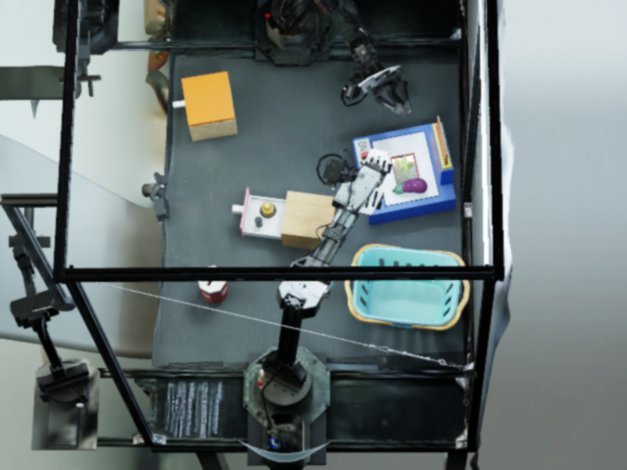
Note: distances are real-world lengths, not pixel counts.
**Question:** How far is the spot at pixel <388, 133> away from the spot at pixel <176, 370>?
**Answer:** approx. 0.77 meters

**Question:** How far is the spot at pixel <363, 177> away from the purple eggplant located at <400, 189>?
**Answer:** approx. 0.34 meters

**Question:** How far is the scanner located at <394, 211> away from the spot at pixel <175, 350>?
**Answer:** approx. 0.62 meters

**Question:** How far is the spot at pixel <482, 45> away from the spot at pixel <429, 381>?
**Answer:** approx. 1.29 meters

